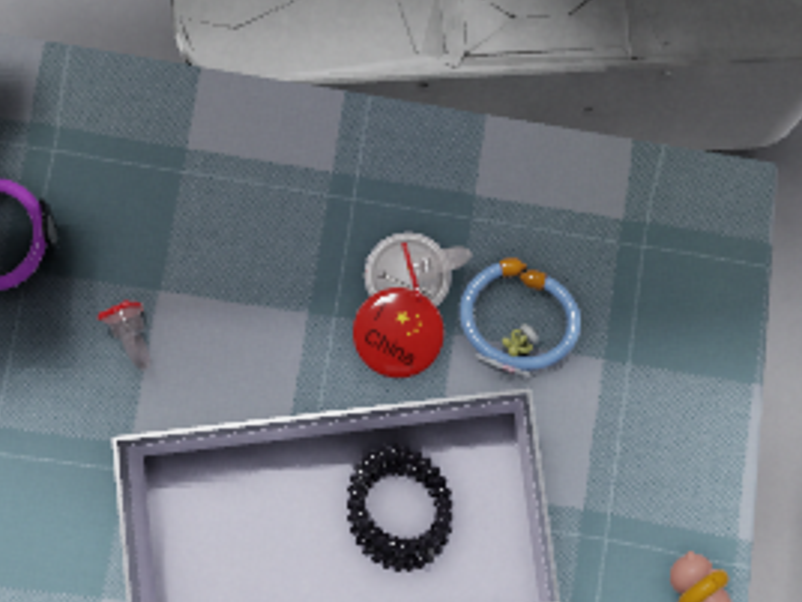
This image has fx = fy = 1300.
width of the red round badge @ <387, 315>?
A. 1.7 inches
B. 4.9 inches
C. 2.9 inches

A

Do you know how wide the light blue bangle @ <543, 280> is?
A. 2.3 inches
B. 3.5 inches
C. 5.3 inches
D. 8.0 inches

A

